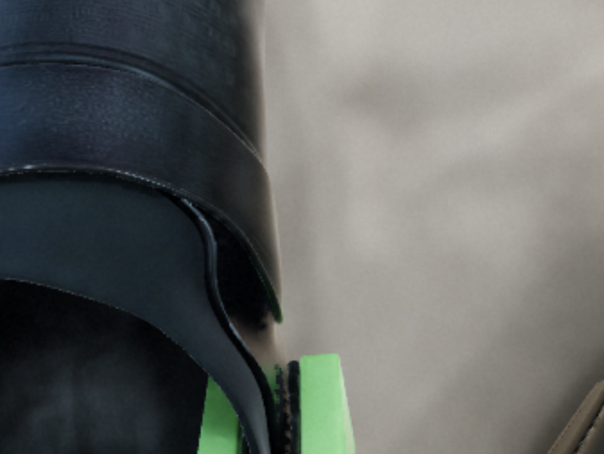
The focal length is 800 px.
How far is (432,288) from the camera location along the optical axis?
0.26 m

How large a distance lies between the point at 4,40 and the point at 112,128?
0.091ft

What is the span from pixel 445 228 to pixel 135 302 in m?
0.16

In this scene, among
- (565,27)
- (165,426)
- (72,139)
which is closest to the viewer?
(72,139)

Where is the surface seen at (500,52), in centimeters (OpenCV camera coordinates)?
(6.2, -5.4, 24.9)

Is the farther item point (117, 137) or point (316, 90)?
point (316, 90)

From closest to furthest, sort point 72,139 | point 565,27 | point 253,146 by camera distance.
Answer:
point 72,139 → point 253,146 → point 565,27

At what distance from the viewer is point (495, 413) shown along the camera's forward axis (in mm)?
260

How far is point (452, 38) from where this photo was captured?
24.9 cm

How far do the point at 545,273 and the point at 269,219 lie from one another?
142 millimetres

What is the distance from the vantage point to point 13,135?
0.12m

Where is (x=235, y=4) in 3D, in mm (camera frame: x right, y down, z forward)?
(-13, -43, 151)

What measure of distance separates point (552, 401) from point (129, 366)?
0.14m

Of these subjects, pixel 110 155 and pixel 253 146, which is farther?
pixel 253 146

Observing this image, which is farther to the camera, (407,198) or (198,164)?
(407,198)

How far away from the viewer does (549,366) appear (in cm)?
25.8

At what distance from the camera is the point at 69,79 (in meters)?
0.12

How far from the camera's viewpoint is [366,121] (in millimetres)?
253

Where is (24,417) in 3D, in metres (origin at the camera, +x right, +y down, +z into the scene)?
(-0.062, 0.042, 0.180)

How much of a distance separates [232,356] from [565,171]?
6.40 inches

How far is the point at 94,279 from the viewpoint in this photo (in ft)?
0.35

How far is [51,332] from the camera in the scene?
0.18 m

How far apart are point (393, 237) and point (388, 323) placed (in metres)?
0.03
